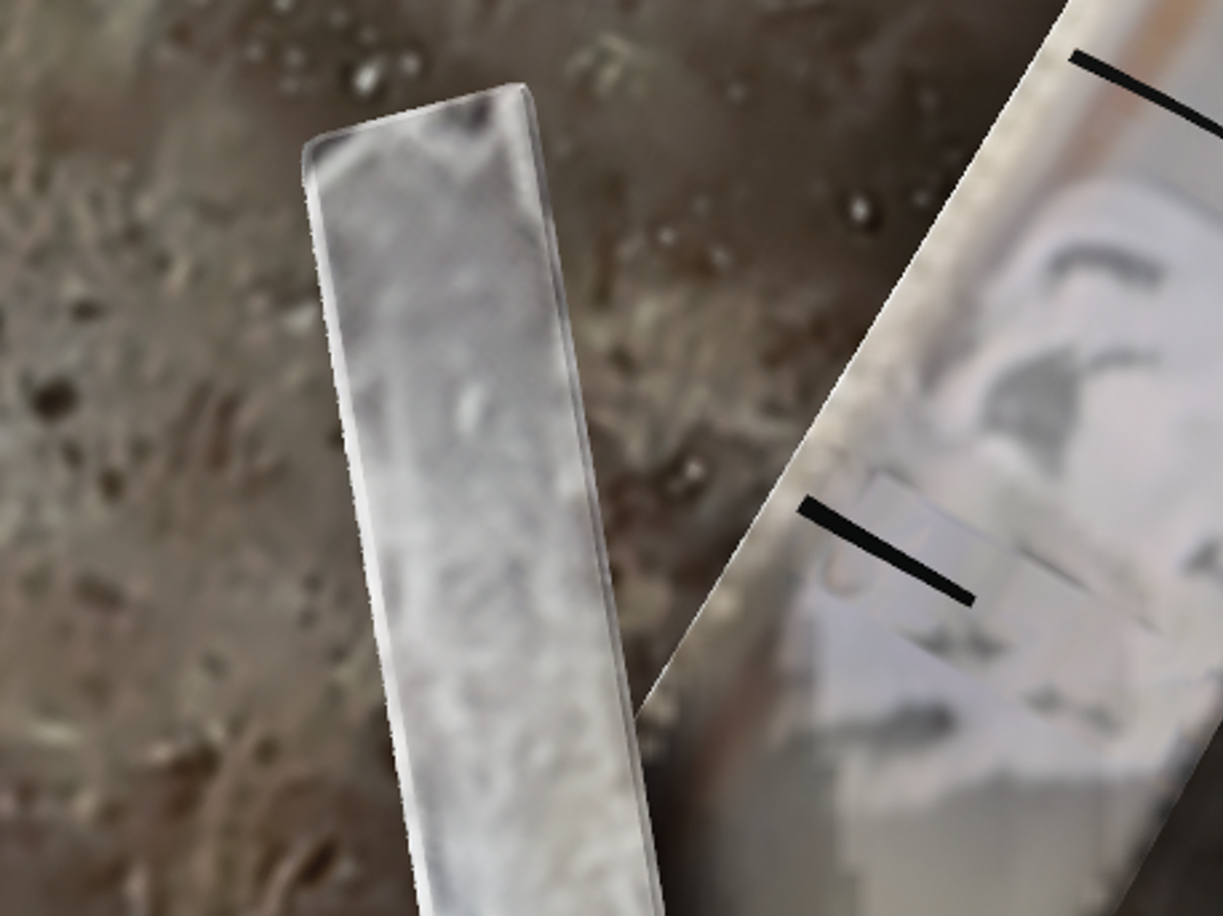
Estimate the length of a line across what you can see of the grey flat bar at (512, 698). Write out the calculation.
Actual size ≈ 2.1 cm
Edges: (390, 718), (627, 680)
Size in pixels = √((627 - 390)² + (718 - 680)²) = 240 px
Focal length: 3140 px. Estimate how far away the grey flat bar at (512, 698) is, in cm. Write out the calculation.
Distance from the camera = focal length · actual size / size in pixels = 3140 · 2.1 / 240 = 27.5 cm
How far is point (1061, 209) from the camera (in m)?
0.300
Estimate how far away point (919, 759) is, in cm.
28.7
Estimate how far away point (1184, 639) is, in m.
0.292
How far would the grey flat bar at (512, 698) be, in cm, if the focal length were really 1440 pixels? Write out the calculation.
Distance from the camera = focal length · actual size / size in pixels = 1440 · 2.1 / 240 = 12.6 cm
